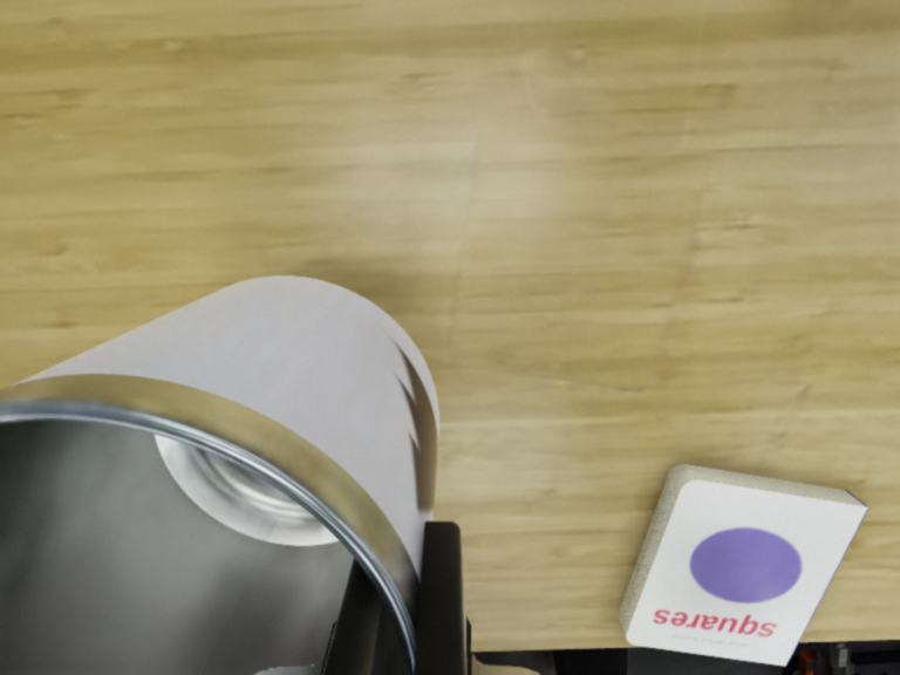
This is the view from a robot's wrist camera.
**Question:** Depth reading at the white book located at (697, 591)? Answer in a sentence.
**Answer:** Measured from the camera, the white book located at (697, 591) is 0.234m away.

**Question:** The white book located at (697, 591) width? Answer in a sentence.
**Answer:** To fit around the white book located at (697, 591), the fingers should spread 0.091m.

